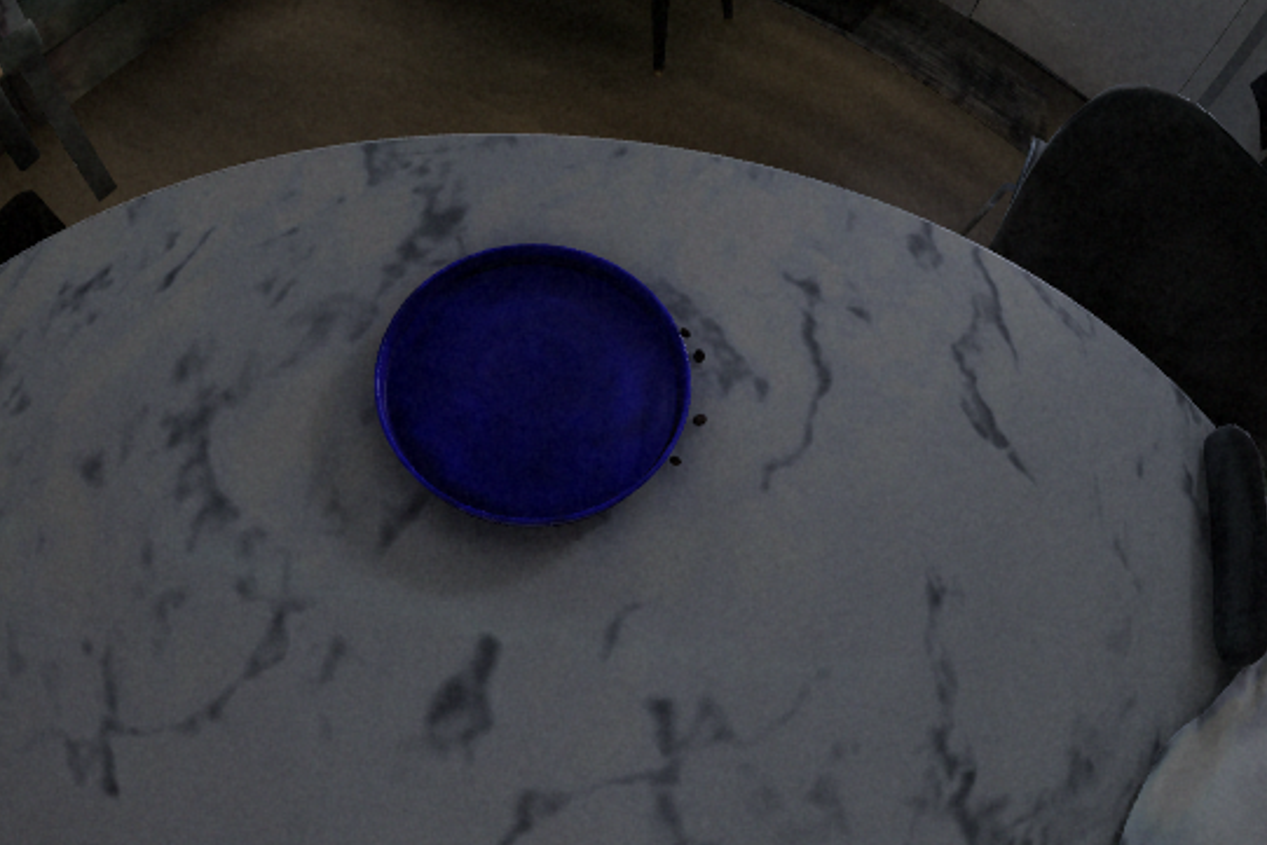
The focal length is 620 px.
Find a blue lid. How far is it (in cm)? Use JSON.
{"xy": [507, 359], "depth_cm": 17.3}
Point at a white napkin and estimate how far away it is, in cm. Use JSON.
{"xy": [1209, 743], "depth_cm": 12.9}
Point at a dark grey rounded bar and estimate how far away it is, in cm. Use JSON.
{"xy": [1240, 626], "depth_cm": 13.8}
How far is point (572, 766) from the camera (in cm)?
13.0
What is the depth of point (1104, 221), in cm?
45.2
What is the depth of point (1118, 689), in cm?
14.4
